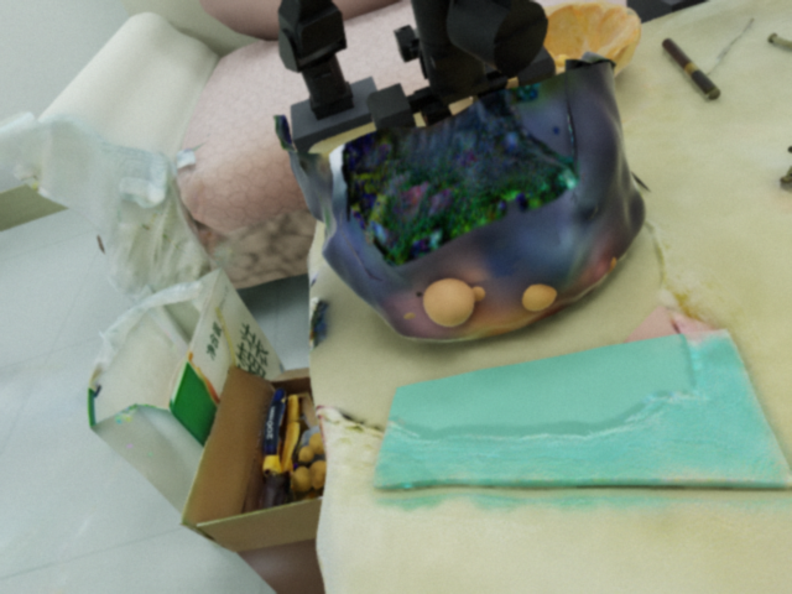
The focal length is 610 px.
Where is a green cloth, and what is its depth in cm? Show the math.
Location: (585, 411)
Endpoints: (391, 408), (760, 407)
Span in the image = √((760 − 391)² + (408 − 407)²) = 369 px
Real span ≈ 23.1 cm
Distance = focal length × real span / span in the image = 610 × 23.1 / 369 = 38.2 cm
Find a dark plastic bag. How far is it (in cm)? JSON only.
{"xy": [551, 167], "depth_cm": 40.3}
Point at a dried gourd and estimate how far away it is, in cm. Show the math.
Location: (456, 302)
Endpoints: (424, 294), (472, 310)
Span in the image = √((472 − 424)² + (310 − 294)²) = 51 px
Real span ≈ 3.6 cm
Distance = focal length × real span / span in the image = 610 × 3.6 / 51 = 43.1 cm
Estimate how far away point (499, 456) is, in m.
0.381
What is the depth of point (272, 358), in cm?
103.2
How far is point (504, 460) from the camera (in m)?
0.377
